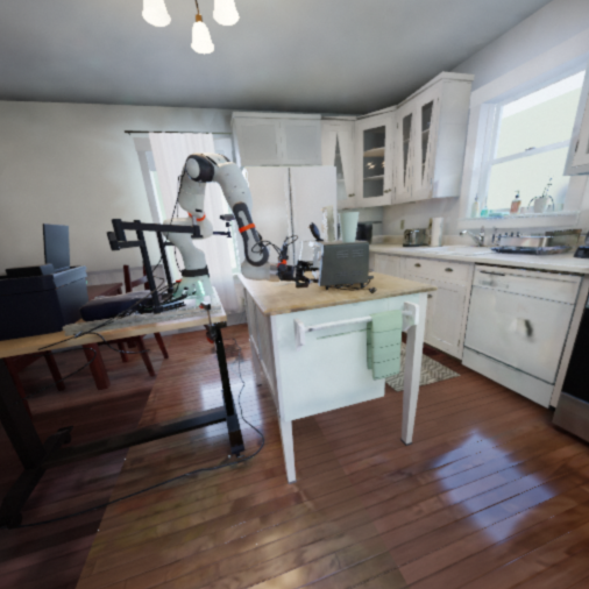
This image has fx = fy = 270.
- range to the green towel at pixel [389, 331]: 1.1 metres.
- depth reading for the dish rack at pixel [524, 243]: 1.8 metres.
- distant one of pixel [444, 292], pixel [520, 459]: Pixel [444, 292].
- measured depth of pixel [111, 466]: 1.4 metres.
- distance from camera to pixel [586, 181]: 1.8 metres.
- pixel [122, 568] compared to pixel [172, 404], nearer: Pixel [122, 568].
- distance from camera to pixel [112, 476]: 1.3 metres.
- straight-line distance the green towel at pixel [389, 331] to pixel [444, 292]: 1.4 metres.
